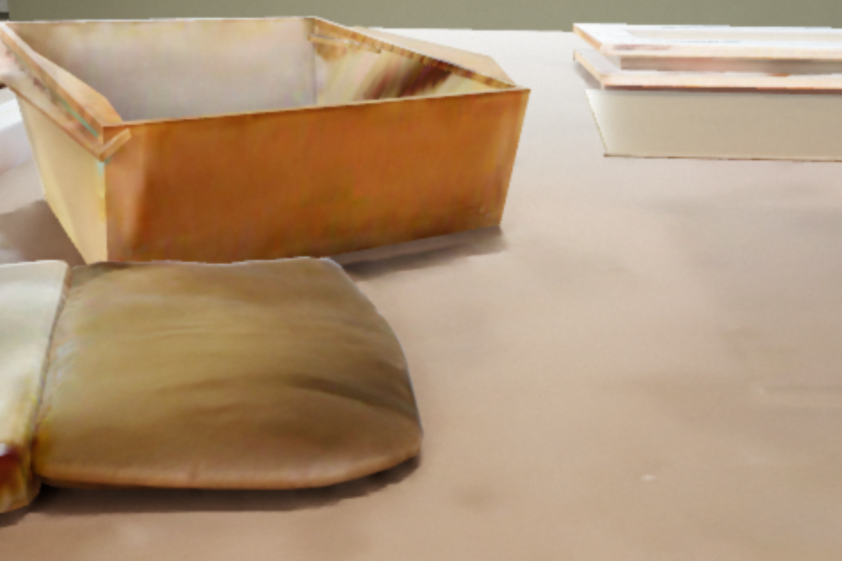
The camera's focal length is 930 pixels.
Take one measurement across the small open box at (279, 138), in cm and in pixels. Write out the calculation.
Physical size ≈ 20.4 cm
Opposite edges: (28, 143), (519, 135)
Size in the image = √((519 − 28)² + (143 − 135)²) = 491 px
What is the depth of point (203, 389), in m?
0.24
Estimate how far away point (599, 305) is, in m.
0.35
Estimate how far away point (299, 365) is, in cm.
26.0
